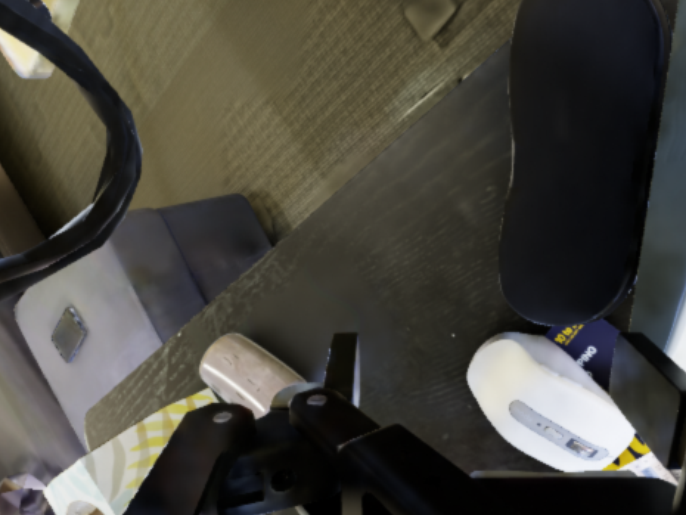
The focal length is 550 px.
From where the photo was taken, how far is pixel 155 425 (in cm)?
49.3

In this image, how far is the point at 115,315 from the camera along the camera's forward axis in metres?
1.201

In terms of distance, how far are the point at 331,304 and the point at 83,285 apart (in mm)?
998

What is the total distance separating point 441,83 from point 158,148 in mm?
926

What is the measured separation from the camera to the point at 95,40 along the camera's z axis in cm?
171.1

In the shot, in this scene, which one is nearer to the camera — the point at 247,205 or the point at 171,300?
the point at 171,300

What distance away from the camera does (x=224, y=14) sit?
1383 mm

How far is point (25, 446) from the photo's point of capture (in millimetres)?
1668

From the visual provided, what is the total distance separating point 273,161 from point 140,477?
3.407 ft

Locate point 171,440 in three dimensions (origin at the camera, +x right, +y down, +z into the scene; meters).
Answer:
(-0.031, 0.034, 0.104)

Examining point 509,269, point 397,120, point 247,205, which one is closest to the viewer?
point 509,269

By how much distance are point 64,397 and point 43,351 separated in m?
0.128

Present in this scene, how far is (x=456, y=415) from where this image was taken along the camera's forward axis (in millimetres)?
371

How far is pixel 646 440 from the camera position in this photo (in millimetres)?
132

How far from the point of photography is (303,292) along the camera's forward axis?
43.0 cm

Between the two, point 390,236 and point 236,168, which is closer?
point 390,236

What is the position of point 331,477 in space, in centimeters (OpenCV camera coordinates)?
(-0.2, 4.7, 11.5)
